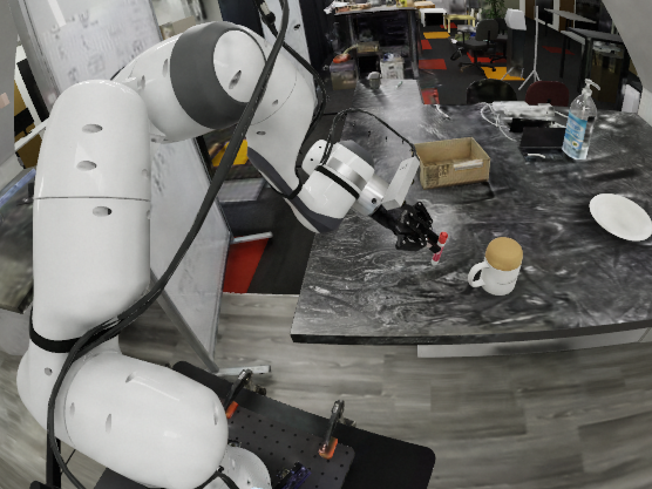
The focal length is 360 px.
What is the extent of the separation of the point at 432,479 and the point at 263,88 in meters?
1.585

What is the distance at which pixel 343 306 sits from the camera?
837mm

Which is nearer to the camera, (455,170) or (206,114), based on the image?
(206,114)

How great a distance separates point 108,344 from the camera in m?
0.305

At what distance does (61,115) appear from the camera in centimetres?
22.1

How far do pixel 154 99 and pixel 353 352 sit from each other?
5.631 feet

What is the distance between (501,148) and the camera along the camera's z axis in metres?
1.253

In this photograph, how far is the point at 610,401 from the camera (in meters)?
1.285

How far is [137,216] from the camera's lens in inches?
10.49

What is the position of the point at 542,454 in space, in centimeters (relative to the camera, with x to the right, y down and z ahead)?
(94.9, 93.0, 122.2)

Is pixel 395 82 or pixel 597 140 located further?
pixel 395 82

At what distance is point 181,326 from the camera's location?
1.464 m

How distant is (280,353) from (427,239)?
1345 mm

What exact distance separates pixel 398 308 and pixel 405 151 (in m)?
0.729

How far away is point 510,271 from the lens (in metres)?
0.719

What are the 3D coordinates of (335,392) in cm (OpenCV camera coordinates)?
(4.7, 71.9, 167.3)

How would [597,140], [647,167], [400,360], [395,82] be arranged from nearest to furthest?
[647,167]
[597,140]
[400,360]
[395,82]

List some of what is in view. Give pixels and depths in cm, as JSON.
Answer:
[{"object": "white plate", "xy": [615, 209], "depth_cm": 90.4}, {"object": "hand sanitizer bottle", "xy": [575, 124], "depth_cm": 106.4}, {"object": "brown cardboard box", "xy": [466, 165], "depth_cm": 106.7}, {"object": "white mug", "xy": [498, 276], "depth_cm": 73.7}]
